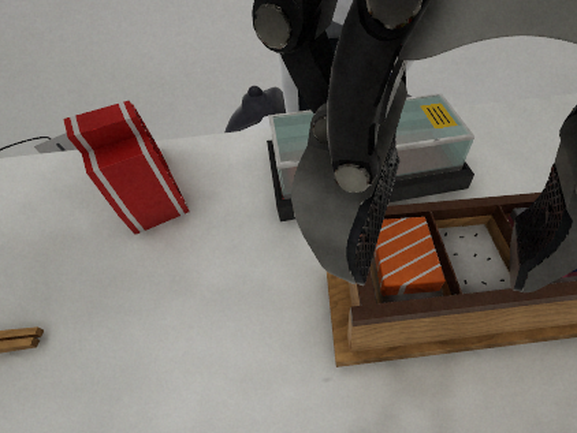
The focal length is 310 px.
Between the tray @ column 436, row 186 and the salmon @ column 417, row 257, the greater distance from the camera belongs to the tray.
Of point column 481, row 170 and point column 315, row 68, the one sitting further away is point column 481, row 170.
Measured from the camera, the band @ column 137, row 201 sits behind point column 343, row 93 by 181 mm.
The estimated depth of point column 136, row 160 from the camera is 223 mm.
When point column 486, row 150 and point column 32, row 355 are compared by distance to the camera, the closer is point column 32, row 355.
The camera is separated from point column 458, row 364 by 159 mm.
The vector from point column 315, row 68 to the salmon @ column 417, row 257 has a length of 103 mm.
